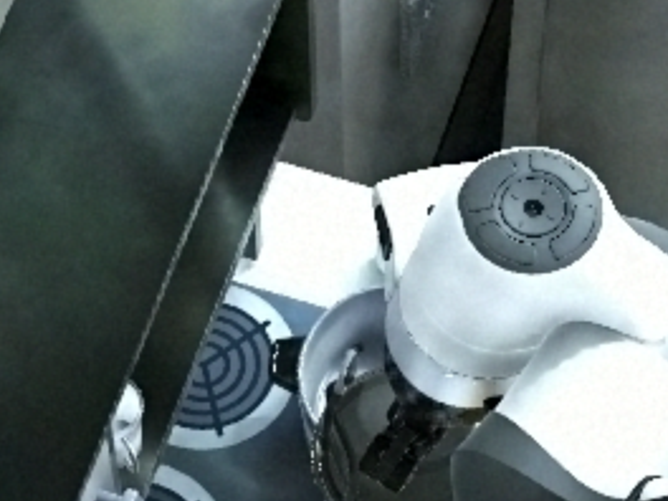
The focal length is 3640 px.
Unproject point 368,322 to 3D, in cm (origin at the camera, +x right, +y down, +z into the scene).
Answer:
(2.1, 4.5, 226.6)

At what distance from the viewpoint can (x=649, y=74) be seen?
105.74 inches

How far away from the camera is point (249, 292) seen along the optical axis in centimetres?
230.4

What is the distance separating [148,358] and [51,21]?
0.208 m

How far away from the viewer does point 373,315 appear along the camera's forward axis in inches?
88.96

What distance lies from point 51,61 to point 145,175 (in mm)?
88

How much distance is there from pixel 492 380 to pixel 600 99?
877 millimetres

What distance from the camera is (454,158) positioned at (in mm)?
3235

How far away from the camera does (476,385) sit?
1.894 meters

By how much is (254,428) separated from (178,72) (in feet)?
1.215

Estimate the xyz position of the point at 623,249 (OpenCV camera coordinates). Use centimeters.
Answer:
(14.2, 0.0, 179.4)

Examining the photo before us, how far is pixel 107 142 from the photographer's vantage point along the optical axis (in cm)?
193.2

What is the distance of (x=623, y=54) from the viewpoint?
2.673 meters

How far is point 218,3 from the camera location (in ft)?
6.472

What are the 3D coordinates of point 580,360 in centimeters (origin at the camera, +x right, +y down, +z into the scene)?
(12.1, 5.4, 179.8)

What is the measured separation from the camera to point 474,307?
5.930 feet
